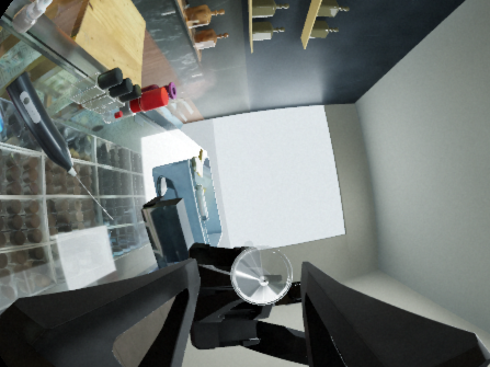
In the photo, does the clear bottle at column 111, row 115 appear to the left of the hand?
Yes.

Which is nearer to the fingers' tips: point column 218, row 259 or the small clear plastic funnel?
The small clear plastic funnel.

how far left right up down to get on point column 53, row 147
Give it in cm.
23.5 centimeters to the left, 6.3 centimeters up.

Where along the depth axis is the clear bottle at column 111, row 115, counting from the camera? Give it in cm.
28.5 centimeters.

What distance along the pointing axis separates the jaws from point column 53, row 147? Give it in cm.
8.3 centimeters.

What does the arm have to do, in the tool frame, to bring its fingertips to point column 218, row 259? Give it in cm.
4.5 centimeters to the left, 6.5 centimeters down, 10.5 centimeters forward.

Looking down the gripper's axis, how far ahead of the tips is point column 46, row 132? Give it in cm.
7.4 centimeters.

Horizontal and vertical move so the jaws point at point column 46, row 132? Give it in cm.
23.3 centimeters to the left, 8.1 centimeters up.

